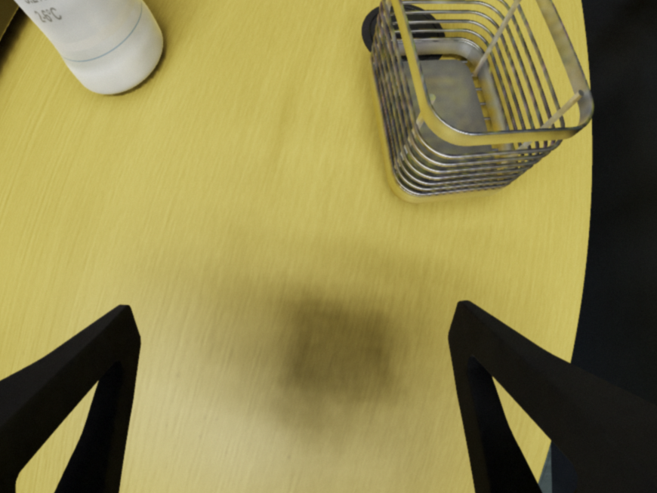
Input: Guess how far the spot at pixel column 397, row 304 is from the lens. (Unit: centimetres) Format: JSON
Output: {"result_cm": 23.7}
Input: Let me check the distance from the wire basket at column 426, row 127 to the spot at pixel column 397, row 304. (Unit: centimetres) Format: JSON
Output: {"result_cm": 10.4}
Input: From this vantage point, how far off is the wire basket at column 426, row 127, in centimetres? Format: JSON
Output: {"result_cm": 24.7}
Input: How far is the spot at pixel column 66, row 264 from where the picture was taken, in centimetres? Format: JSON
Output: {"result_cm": 23.4}
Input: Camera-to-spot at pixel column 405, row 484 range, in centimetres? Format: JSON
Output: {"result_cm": 22.0}
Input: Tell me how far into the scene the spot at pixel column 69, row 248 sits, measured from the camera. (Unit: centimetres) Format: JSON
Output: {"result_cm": 23.6}
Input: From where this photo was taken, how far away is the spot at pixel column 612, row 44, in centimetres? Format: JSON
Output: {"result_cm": 66.8}
